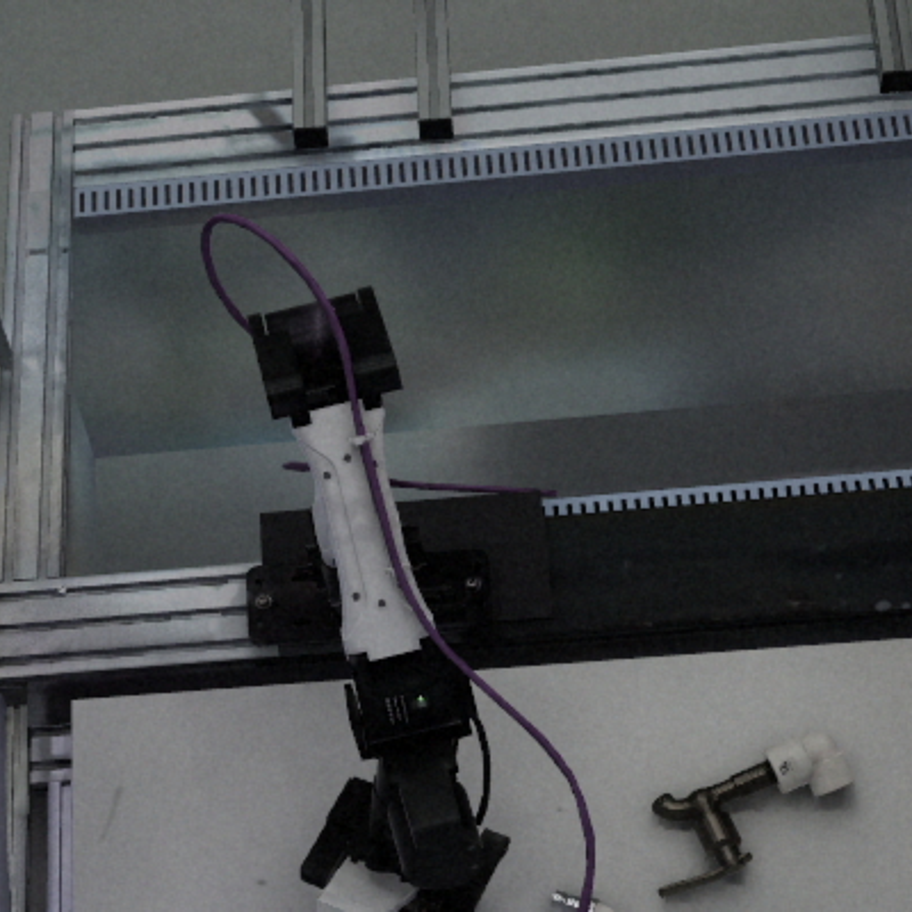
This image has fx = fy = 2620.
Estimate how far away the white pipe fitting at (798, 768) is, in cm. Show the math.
Physical size ≈ 5.2 cm
Edge pixels: (777, 778), (839, 752)
Size in pixels = √((839 - 777)² + (778 - 752)²) = 67 px
Depth = focal length × physical size / size in pixels = 2620 × 5.2 / 67 = 203.3 cm
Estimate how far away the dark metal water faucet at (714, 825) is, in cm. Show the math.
Physical size ≈ 7.1 cm
Edge pixels: (702, 788), (731, 875)
Size in pixels = √((731 - 702)² + (875 - 788)²) = 92 px
Depth = focal length × physical size / size in pixels = 2620 × 7.1 / 92 = 202.2 cm
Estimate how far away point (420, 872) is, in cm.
180.7
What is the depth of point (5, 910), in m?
2.089
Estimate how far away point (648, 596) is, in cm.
213.4
